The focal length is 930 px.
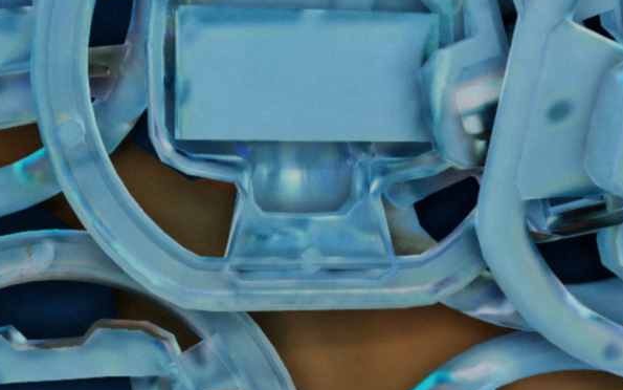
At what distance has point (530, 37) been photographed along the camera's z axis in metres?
0.175

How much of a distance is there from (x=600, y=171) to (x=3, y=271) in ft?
0.401

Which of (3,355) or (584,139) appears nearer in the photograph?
(584,139)

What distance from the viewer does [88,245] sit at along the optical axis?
196mm

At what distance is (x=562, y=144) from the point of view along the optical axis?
0.179 m

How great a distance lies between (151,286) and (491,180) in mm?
69

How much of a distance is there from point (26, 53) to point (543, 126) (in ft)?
0.340

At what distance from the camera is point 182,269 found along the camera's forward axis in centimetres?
18.1

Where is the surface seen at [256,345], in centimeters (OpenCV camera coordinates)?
(-1.2, 3.1, 19.5)

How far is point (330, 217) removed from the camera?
189 millimetres

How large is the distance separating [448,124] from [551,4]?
2.9 cm

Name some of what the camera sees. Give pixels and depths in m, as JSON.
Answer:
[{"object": "light blue housing", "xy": [563, 76], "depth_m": 0.175}]

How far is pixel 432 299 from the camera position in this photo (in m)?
0.189

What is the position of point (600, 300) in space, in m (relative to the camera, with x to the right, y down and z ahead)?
(0.061, 0.022, 0.199)

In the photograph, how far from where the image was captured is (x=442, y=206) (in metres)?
0.204

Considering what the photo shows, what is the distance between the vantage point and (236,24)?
18.1cm
